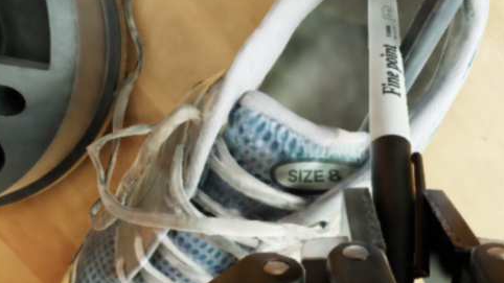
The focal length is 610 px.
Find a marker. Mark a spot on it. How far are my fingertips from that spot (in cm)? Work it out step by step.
Where the fingertips would meet: pixel (390, 222), depth ~ 17.1 cm
Marker: pixel (384, 31), depth ~ 20.5 cm
Forward = object depth - fingertip depth = 20.5 - 17.1 = 3.4 cm
Right of the fingertips ~ 0.4 cm
Down from the fingertips ~ -6.3 cm
Straight-line distance = sqrt(forward**2 + right**2 + down**2) = sqrt(3.4**2 + 0.4**2 + (-6.3)**2) = 7.2 cm
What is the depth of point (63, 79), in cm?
25.2
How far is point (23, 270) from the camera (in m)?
0.33
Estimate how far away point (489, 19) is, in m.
0.29
